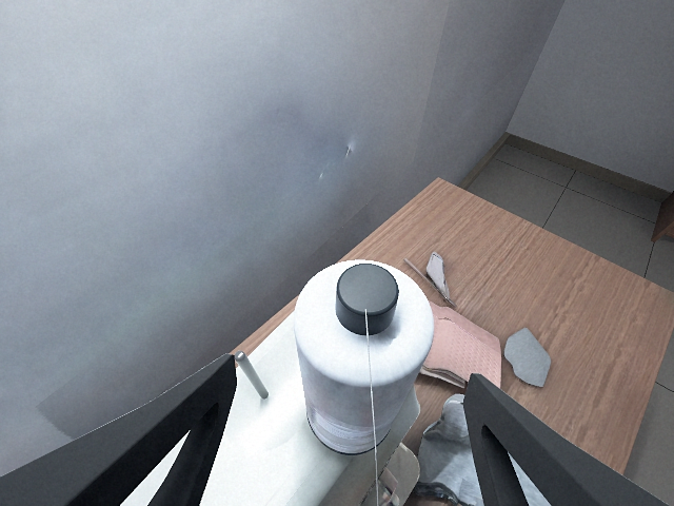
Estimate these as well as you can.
### State how much farther from the camera the grey offcut located at (527, 361) is than the white thread cone located at (392, 334).
A: 19.1 cm B: 36.4 cm C: 69.3 cm
B

### How far away does the white packet located at (434, 268) sit from the point where this was shot?
A: 28.1 cm B: 55.3 cm
B

### How far is the white thread cone located at (392, 334) from the grey offcut located at (527, 361)?
A: 27.0 cm B: 78.8 cm C: 46.1 cm
C

